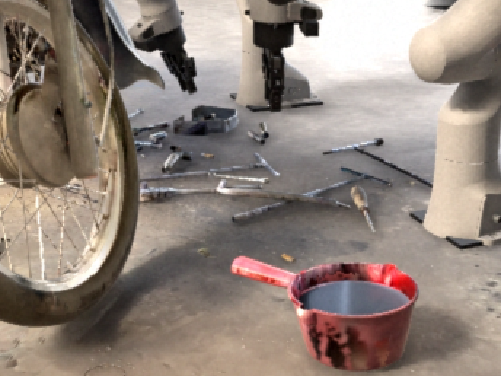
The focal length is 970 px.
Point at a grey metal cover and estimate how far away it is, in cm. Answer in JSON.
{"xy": [229, 114], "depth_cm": 241.1}
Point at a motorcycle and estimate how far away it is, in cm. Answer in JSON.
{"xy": [42, 140], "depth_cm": 135.6}
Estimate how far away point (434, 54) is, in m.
1.587
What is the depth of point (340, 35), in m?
3.512
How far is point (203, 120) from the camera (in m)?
2.335
